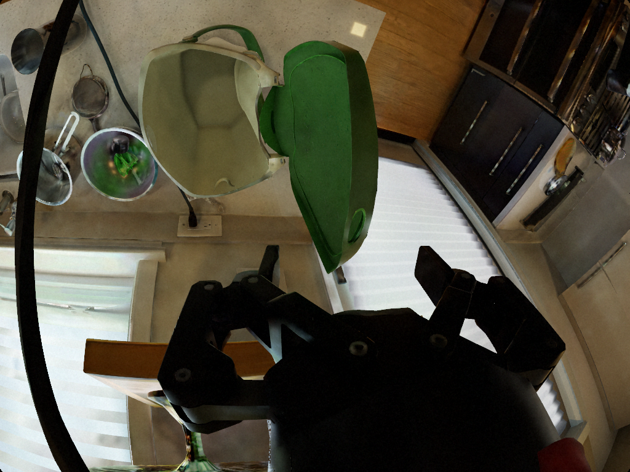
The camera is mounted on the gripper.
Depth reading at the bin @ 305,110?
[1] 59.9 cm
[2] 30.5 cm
2
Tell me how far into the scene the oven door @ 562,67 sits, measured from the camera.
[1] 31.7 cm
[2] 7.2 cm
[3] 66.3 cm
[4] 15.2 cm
3
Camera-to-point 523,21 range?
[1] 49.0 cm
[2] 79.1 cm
2
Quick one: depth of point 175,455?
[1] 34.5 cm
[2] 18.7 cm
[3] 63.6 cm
1
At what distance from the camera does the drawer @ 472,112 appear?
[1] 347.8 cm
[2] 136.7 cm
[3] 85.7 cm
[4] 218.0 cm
2
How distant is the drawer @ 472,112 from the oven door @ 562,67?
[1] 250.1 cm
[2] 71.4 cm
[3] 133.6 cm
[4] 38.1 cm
2
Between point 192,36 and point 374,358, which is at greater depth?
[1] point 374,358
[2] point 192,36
2
